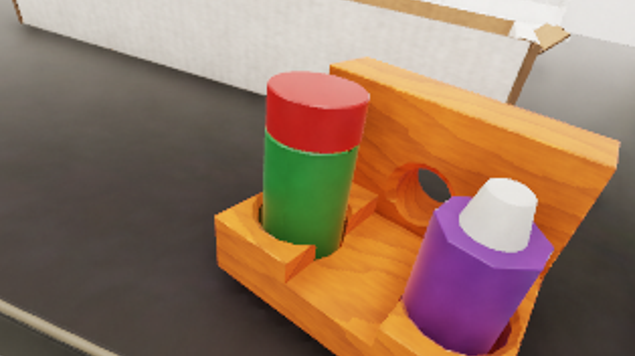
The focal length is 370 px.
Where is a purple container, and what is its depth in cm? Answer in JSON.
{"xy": [462, 278], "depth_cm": 5.2}
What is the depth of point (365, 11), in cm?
14.2
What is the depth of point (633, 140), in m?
0.218
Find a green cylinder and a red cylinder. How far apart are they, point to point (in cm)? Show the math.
Green cylinder: at (302, 217), depth ≈ 7.0 cm
Red cylinder: at (322, 114), depth ≈ 5.8 cm
Gap across the image ≈ 1.7 cm
Depth gap = 7.0 − 5.8 = 1.2 cm
Straight-line distance = √(gap across the image² + depth gap²) = √(1.7² + 1.2²) = 2.1 cm
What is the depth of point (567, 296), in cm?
9.8
